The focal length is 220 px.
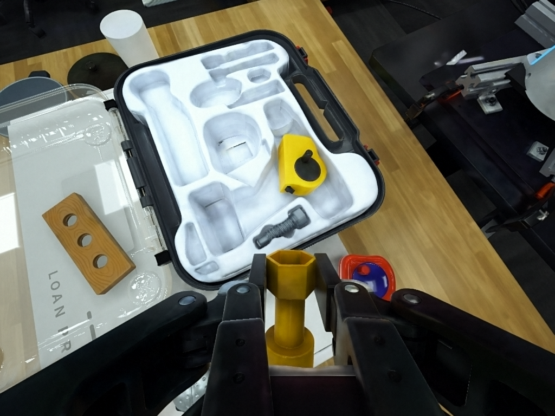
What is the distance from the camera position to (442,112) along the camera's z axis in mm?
438

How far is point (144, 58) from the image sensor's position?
0.430 metres

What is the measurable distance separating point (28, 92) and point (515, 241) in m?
1.860

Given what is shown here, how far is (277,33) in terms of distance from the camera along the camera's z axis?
11.66 inches

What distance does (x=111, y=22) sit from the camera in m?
0.396

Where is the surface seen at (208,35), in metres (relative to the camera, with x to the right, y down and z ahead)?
(-0.158, -0.395, 0.506)

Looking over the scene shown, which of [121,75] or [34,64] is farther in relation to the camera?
[34,64]

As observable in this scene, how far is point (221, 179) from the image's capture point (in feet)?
0.729

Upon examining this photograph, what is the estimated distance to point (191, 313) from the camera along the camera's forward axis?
0.227 ft

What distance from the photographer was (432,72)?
450mm

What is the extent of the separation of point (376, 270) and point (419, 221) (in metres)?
0.227

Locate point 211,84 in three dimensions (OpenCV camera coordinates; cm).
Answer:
(-8.0, -14.9, 26.8)

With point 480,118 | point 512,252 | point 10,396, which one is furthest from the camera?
point 512,252

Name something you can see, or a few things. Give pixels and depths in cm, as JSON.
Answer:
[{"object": "grey toy bolt", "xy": [299, 218], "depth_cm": 20.9}, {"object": "white round container", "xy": [124, 38], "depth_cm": 38.7}, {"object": "brown wooden block", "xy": [95, 251], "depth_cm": 22.9}, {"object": "yellow toy tape measure", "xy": [299, 165], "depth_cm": 23.6}]

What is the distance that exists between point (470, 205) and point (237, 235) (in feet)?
4.717

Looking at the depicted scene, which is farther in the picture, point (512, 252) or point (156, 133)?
point (512, 252)

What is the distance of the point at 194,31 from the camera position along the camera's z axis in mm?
508

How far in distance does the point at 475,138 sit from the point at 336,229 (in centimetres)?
40.4
